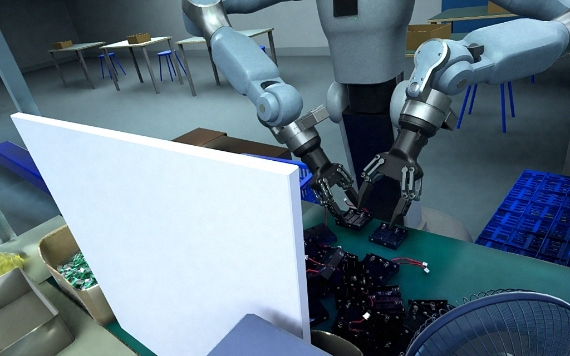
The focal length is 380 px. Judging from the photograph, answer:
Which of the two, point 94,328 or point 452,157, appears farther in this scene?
point 452,157

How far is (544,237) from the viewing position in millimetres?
1185

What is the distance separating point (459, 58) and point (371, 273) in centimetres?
40.6

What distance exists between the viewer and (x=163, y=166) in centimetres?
32.1

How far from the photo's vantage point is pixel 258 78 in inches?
32.99

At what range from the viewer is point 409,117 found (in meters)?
0.664

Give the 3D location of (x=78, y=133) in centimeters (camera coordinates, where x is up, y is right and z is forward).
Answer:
(4.7, -21.7, 40.0)

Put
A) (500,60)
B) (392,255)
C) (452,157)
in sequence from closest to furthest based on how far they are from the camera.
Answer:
(500,60) → (392,255) → (452,157)

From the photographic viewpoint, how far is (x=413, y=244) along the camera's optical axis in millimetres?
782

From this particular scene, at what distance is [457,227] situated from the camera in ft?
4.905

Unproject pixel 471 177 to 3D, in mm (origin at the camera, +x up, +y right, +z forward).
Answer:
(5, 1132, 2309)

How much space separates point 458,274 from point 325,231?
0.916 ft

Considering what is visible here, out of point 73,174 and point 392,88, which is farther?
point 392,88

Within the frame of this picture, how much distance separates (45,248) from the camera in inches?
33.44

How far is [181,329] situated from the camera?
497 millimetres

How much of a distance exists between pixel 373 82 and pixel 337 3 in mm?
226

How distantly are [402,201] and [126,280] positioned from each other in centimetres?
46.0

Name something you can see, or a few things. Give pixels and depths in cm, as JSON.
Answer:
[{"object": "piled battery holder", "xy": [342, 266], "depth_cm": 66.8}, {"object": "black battery holder", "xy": [360, 217], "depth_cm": 86.6}]
